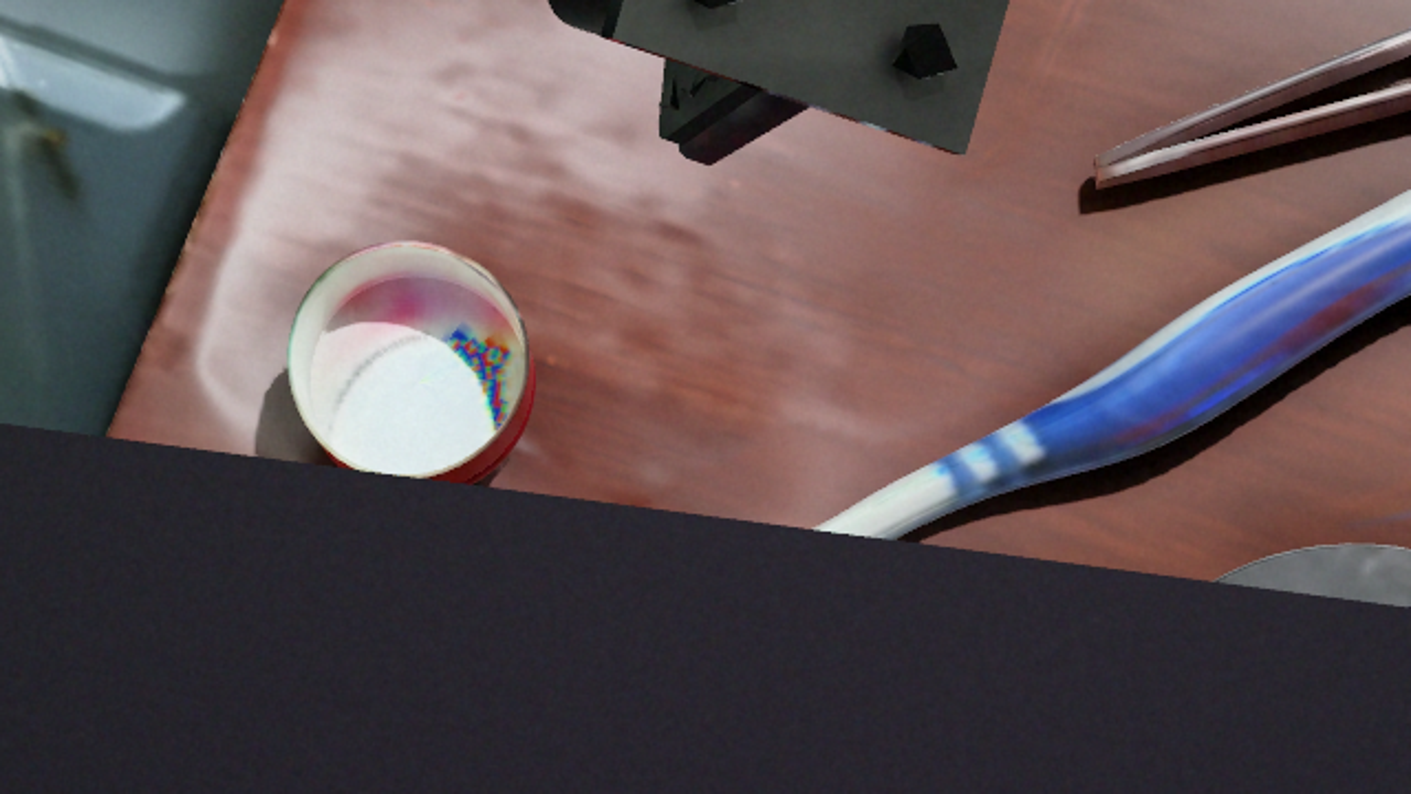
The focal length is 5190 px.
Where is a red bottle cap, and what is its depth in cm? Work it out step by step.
Pixel: (426, 356)
Edge pixels: (289, 342), (535, 374)
Span in pixels = √((535 − 289)² + (374 − 342)²) = 248 px
Real span ≈ 3.2 cm
Distance from the camera = focal length × real span ÷ span in pixels = 5190 × 3.2 ÷ 248 = 67.0 cm
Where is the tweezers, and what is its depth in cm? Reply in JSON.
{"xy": [1156, 162], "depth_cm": 65.7}
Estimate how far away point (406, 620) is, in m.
0.25
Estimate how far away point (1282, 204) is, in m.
0.66
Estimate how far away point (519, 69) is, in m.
0.67
